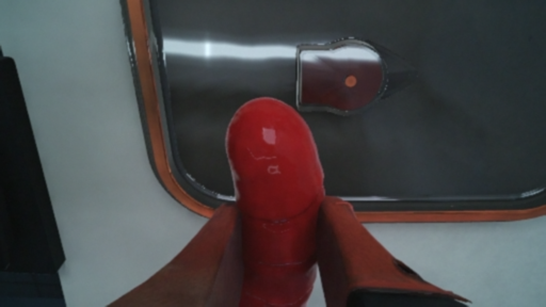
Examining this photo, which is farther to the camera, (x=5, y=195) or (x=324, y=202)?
(x=5, y=195)

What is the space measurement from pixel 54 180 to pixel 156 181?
0.06 meters

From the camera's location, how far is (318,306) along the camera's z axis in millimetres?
245

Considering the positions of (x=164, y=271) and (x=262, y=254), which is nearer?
(x=164, y=271)

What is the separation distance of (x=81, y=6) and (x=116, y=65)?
0.090 ft

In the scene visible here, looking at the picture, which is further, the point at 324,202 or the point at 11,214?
the point at 11,214

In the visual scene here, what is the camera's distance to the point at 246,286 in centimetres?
12.1

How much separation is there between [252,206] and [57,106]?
0.13m

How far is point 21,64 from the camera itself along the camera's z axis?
0.18 m

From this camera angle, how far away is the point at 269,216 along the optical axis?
0.10 meters

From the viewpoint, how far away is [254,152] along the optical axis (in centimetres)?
9.9

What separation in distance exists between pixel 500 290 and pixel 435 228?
6.9cm

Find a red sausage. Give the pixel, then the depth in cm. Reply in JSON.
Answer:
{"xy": [282, 270], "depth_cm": 11.4}

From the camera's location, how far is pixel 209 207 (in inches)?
7.54

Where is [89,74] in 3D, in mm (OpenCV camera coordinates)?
(-86, -37, 178)

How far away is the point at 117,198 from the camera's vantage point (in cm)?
20.9

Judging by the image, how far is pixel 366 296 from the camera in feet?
0.21

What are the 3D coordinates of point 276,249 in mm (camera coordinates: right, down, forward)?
(1, 28, 110)
